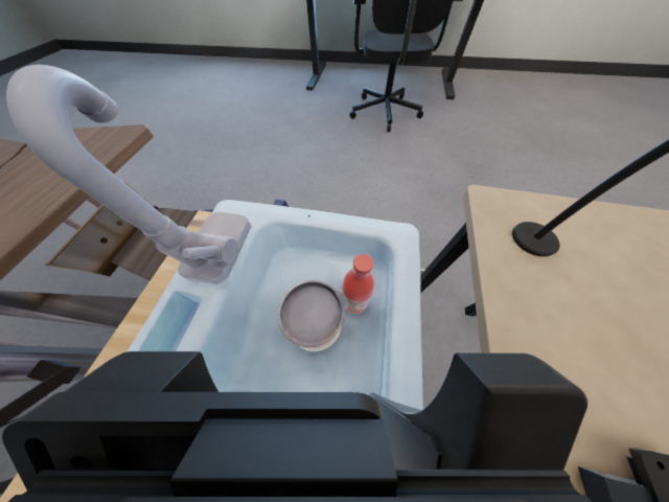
Answer this for the image: pixel 645,388 closer to the camera than the gray faucet knob located at 187,254? No.
For this image, determine the depth of the red bottle located at 361,290. In inches, please. Approximately 7.5 inches.
Between the gray faucet knob located at 187,254 and the gray faucet spout located at 37,96, what's the distance? In inches, please. Approximately 4.1 inches.
Order pixel 312,413 and the gray faucet spout located at 37,96 by distance to the camera: which is closest? Pixel 312,413.
Say which is more distant from the camera: pixel 492,199 or pixel 650,436. Pixel 492,199.
Tell me how far into the scene pixel 201,409 sits, measured from the camera. In inches, please. Approximately 1.3 inches.
Say the depth of pixel 522,217. In inches, please. Approximately 15.6 inches.
